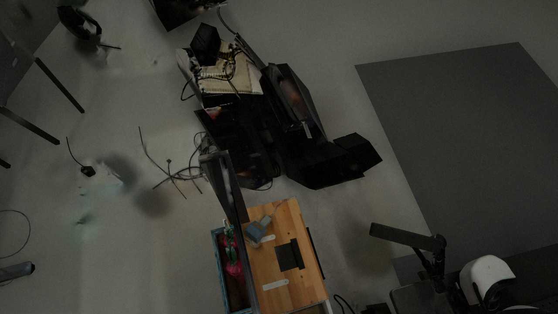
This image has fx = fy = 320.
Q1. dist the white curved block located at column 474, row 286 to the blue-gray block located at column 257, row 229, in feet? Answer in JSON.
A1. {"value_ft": 2.2}

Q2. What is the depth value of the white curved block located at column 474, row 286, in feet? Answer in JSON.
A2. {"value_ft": 2.9}

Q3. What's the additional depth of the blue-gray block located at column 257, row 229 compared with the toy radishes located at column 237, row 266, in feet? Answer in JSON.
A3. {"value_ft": 0.5}

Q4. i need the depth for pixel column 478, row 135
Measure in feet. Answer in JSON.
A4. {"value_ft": 7.1}

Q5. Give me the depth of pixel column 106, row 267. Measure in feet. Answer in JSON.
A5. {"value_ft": 5.5}

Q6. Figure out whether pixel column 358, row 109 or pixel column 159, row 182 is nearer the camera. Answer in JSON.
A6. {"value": "pixel column 159, row 182"}

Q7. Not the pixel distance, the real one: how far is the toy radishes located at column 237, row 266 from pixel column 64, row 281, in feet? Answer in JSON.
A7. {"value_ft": 4.0}

